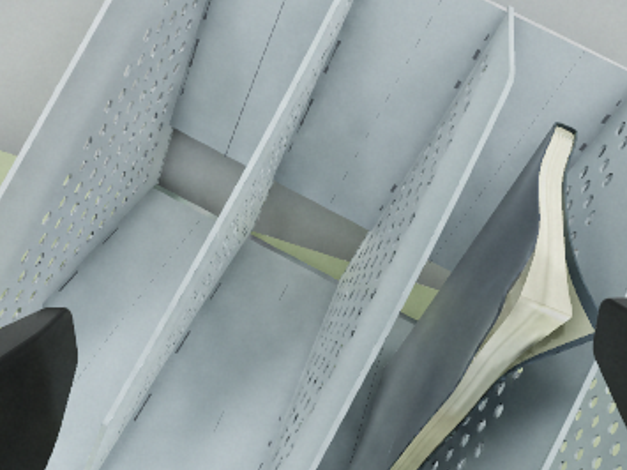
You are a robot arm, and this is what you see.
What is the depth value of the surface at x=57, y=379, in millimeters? Estimated at 100 millimeters.
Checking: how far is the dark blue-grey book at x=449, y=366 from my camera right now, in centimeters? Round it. 29 centimeters or so.
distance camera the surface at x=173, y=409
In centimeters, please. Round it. Roughly 39 centimeters.
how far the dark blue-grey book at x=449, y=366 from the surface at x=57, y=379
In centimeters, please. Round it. Approximately 21 centimeters.
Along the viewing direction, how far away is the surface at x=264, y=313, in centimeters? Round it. Depth: 47 centimeters.
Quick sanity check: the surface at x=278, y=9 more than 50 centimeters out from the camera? no
